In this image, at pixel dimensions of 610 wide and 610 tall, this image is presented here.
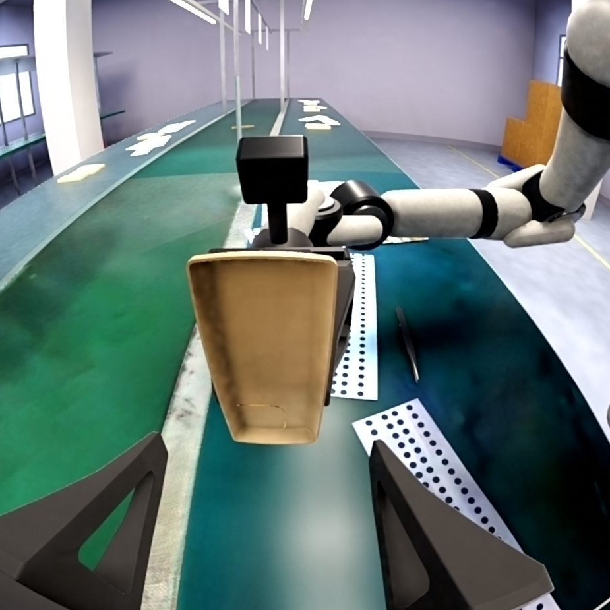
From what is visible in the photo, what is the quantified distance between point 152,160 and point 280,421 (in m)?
1.29

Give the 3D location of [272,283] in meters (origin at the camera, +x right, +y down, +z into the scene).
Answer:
(-0.013, -0.008, 0.128)

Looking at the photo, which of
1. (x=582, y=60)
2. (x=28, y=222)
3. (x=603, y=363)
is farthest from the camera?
(x=603, y=363)

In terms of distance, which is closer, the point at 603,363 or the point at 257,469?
the point at 257,469

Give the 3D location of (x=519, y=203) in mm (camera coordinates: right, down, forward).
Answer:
(272, -118, 341)

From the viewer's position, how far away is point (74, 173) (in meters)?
1.04

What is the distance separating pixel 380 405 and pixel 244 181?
259 mm

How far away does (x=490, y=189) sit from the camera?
0.35 m

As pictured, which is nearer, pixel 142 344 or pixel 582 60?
pixel 582 60

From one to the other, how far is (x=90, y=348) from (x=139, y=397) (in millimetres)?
121

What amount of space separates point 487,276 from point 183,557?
576 mm

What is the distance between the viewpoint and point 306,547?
0.717 feet

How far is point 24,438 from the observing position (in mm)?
258

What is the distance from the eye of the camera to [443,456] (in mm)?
278

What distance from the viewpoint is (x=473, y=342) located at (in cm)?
39.7

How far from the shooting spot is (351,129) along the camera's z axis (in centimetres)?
165.7

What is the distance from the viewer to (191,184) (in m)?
0.88

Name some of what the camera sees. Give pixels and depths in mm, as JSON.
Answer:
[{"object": "beige phone case", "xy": [260, 298], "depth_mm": 132}]
